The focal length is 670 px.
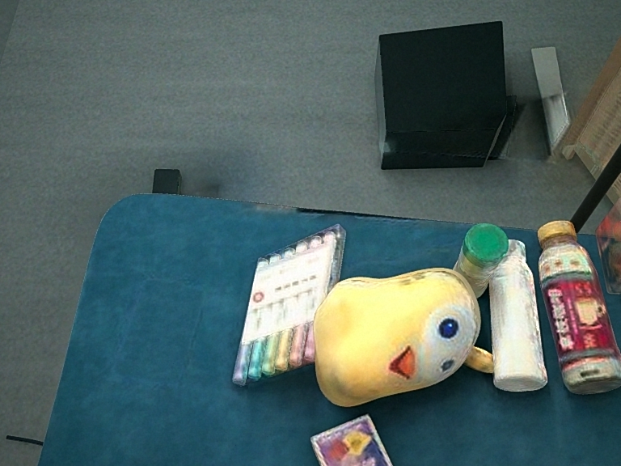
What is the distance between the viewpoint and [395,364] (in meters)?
0.61

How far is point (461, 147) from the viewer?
1633mm

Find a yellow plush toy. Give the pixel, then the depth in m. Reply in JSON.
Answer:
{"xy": [403, 324], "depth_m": 0.622}

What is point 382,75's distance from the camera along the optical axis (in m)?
1.66

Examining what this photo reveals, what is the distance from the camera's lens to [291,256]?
2.437ft

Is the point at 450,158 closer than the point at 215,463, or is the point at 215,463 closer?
the point at 215,463

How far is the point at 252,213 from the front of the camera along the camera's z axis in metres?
0.79

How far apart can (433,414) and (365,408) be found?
0.223 feet

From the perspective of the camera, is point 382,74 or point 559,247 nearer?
point 559,247

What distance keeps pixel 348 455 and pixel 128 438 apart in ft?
0.71

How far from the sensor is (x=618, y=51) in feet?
4.62

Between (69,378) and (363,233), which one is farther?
(363,233)

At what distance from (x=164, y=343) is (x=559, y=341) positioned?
40.5cm

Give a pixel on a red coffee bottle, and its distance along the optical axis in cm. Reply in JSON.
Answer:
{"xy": [587, 318], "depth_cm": 66.1}

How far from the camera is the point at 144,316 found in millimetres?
727

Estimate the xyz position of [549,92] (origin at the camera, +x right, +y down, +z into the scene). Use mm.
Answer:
(646, -379, 1819)

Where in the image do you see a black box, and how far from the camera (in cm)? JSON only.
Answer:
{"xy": [420, 113], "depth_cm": 159.7}

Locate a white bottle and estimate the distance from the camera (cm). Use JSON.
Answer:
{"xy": [509, 282], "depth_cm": 69.3}

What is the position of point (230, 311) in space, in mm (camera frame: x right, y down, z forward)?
(-86, 85, 729)

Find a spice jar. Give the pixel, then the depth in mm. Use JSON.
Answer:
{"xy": [471, 264], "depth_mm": 664}

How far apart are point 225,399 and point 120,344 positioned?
128mm

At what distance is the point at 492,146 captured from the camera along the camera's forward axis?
1.67 metres
